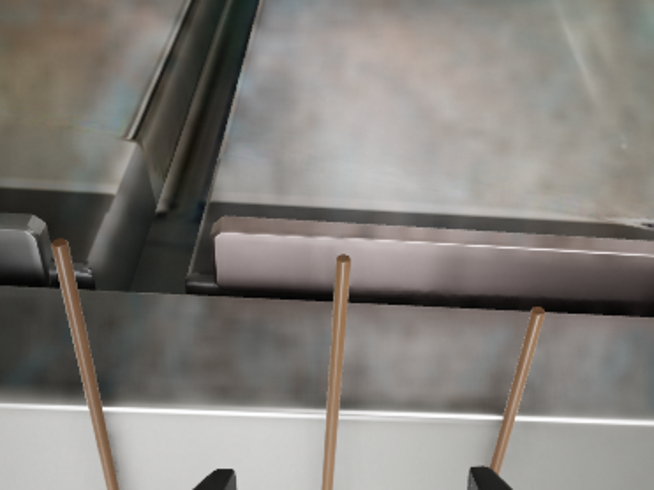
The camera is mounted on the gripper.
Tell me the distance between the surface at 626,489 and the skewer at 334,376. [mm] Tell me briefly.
roughly 94 mm
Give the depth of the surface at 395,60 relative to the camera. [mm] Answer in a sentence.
It's about 341 mm away.
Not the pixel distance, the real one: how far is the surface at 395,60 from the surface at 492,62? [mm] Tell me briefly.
Estimated: 45 mm.
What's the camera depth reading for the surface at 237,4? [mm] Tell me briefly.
471 mm from the camera.
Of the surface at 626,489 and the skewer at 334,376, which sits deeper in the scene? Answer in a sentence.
The farther one is the surface at 626,489.
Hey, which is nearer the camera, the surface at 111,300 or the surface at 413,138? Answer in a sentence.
I'd say the surface at 111,300.
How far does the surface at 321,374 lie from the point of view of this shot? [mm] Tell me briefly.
196 mm, roughly.
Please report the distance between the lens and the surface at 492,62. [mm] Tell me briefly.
Estimated at 344 mm.
